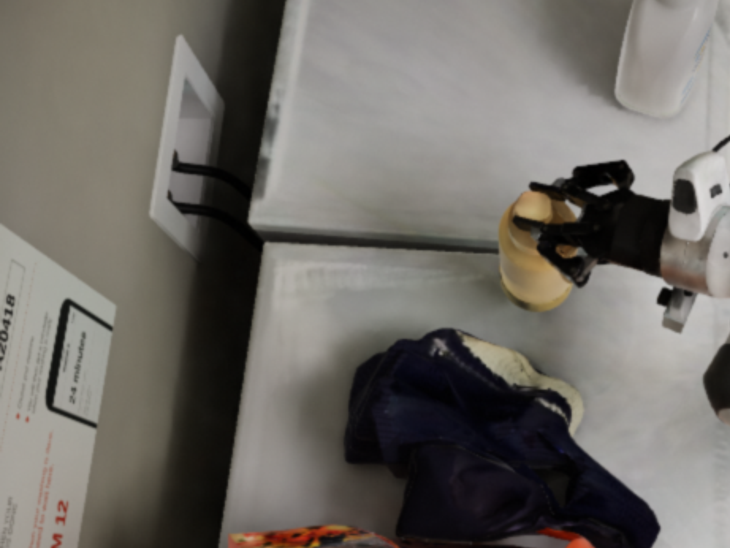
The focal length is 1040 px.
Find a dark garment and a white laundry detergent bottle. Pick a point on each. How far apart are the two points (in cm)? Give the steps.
Dark garment: pixel (507, 507), depth ≈ 113.9 cm
White laundry detergent bottle: pixel (659, 70), depth ≈ 128.3 cm
Gap in the image plane ≈ 54.3 cm
Depth gap = 128.3 - 113.9 = 14.4 cm
Straight-line distance = √(gap in the image plane² + depth gap²) = √(54.3² + 14.4²) = 56.2 cm
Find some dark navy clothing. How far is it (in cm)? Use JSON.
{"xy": [494, 387], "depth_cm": 125.3}
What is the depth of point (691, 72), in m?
1.325
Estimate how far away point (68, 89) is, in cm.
117.9
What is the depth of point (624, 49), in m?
1.309
